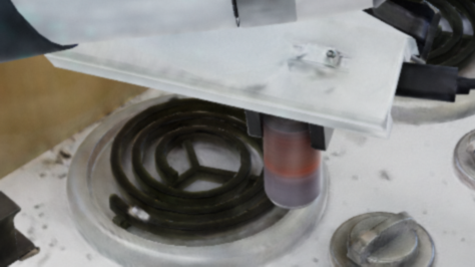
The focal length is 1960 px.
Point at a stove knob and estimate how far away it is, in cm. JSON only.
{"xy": [365, 239], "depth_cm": 96.4}
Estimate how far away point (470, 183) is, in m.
1.020
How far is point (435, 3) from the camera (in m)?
1.115
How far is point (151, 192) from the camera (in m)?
0.994
